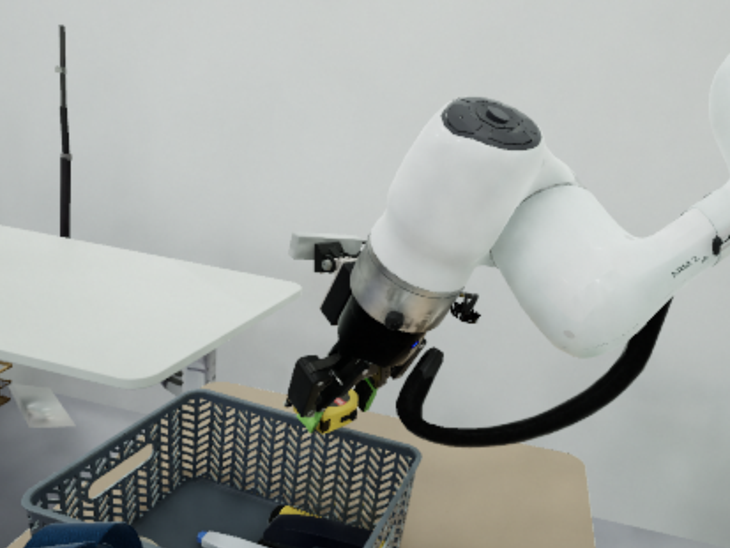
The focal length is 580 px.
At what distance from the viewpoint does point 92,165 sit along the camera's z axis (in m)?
2.253

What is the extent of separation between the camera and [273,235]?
2118mm

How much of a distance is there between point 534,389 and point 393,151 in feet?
3.113

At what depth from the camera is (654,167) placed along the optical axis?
1681 mm

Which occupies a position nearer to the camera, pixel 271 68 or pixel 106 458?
pixel 106 458

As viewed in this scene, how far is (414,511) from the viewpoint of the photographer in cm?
71.8

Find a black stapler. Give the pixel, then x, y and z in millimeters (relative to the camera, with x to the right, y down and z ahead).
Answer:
(342,547), at (-21, 278, 599)

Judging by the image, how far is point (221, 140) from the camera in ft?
6.817

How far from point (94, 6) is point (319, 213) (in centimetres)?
100.9

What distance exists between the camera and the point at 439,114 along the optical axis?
396mm

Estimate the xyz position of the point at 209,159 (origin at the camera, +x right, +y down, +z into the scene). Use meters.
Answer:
(-0.529, -0.395, 2.111)

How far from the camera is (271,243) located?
2.128 metres

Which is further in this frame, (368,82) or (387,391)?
(387,391)

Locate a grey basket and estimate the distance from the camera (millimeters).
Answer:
[198, 506], 708 millimeters

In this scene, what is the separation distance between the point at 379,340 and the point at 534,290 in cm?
14.0

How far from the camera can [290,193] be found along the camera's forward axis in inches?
80.92

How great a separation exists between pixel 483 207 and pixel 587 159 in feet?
4.950

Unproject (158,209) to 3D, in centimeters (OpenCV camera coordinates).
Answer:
(-73.7, -23.3, 222.4)
